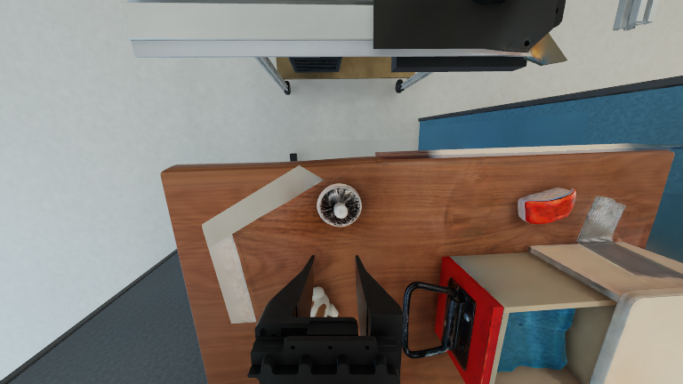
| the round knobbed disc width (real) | 1.8 in |
